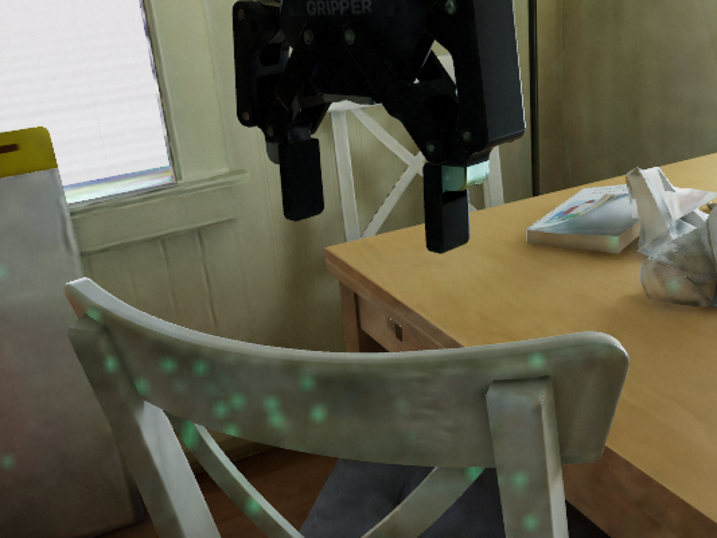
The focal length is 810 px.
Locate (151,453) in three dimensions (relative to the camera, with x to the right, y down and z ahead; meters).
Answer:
(-0.167, 0.149, 0.653)

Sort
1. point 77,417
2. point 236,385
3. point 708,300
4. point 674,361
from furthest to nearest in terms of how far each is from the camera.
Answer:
point 77,417
point 708,300
point 674,361
point 236,385

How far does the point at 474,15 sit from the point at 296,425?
1.059 ft

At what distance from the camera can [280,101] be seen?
375 mm

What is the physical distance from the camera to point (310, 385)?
0.503 m

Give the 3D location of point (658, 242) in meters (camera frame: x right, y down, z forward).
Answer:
(0.373, -0.033, 1.009)

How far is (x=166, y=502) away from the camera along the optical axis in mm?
681

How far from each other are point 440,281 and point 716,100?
0.965 metres

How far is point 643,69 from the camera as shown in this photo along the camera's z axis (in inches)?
70.99

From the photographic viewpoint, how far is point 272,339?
1938 millimetres

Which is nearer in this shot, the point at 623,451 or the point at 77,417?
the point at 623,451

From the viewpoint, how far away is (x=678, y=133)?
175.5 cm

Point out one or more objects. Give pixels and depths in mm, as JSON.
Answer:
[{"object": "white chair", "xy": [374, 226], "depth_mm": 1800}, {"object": "book", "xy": [585, 223], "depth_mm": 1083}, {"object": "black pole", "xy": [533, 10], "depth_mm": 1765}]

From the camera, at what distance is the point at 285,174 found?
1.284 feet

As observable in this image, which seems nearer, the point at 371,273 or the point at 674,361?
the point at 674,361

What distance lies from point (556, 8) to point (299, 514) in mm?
1345

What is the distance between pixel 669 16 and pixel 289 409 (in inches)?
59.10

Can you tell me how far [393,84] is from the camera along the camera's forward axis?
319mm
